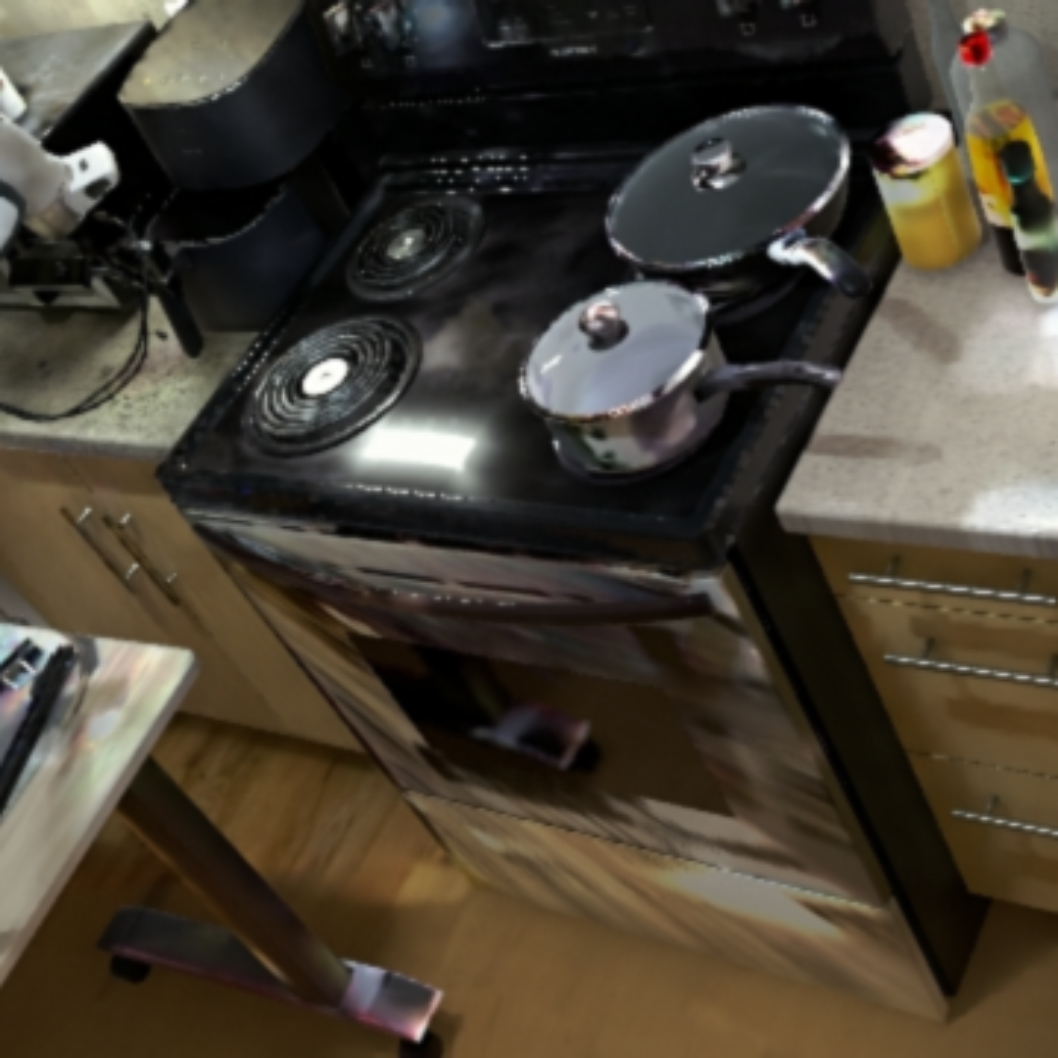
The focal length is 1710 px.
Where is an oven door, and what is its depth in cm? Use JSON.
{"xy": [621, 665], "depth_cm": 181.0}
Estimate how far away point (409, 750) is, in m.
2.285
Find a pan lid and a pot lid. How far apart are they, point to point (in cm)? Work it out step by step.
Pan lid: at (759, 201), depth ≈ 172.6 cm
Pot lid: at (586, 357), depth ≈ 163.0 cm
Offset across the image ≈ 24.7 cm
Depth offset = 172.6 − 163.0 = 9.6 cm
Total distance = √(offset across the image² + depth offset²) = √(24.7² + 9.6²) = 26.5 cm
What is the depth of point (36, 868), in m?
1.791
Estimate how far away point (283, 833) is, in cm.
285.6
